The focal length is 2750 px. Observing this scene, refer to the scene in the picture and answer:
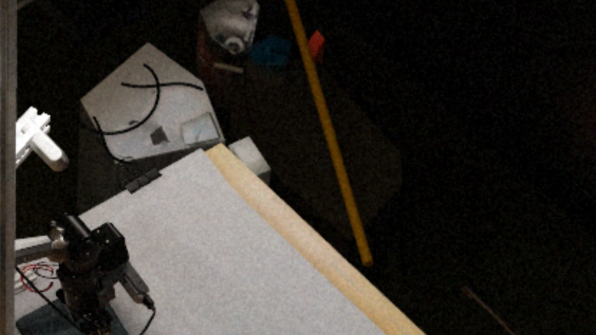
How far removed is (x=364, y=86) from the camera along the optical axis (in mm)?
6057

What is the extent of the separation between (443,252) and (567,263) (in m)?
0.263

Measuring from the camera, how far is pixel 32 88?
5.973 m

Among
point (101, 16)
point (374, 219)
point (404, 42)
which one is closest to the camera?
point (101, 16)

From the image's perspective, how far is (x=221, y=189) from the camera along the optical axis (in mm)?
4832

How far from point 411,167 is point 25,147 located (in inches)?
97.39

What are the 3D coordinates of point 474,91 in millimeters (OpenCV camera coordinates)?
(381, -164, 5936)

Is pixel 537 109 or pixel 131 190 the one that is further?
pixel 537 109

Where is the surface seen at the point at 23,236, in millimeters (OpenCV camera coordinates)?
(-568, 143, 5691)

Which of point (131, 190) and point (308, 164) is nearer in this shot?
point (131, 190)

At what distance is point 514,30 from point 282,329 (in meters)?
1.310

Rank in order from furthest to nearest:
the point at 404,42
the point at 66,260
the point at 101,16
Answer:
the point at 404,42
the point at 66,260
the point at 101,16

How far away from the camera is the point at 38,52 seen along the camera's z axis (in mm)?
6046

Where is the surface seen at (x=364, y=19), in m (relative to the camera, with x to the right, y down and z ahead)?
(0.147, -0.329, 6.123)

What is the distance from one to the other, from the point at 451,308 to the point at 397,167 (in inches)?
12.64

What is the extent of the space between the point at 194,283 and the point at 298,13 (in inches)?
52.73

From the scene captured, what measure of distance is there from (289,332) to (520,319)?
1126 millimetres

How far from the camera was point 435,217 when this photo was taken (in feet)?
19.091

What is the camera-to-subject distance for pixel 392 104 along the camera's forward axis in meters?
6.030

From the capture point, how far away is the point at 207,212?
4.794m

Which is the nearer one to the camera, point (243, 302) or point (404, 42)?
point (243, 302)

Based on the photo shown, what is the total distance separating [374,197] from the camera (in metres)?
5.682

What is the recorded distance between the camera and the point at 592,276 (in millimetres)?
5745
